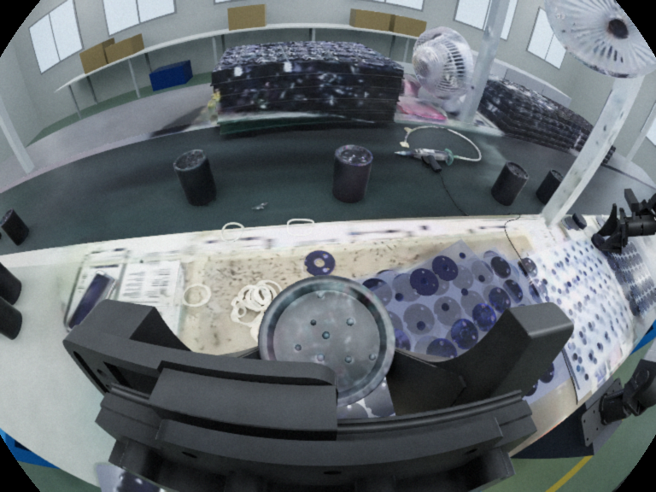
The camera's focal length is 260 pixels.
How far off is the white dotted sheet seen at (591, 298) from whoever took this picture? No need to be exact. ~36 cm.
Compared with the small white fan seen at (444, 45), is the grey frame post seen at (602, 140) farther from the camera? (yes/no) No.
Please compare the spot at (356, 466) and the spot at (286, 125) and say which is nearer to the camera. The spot at (356, 466).
Given the spot at (321, 318) and the spot at (243, 202), return the one closer to the camera. The spot at (321, 318).
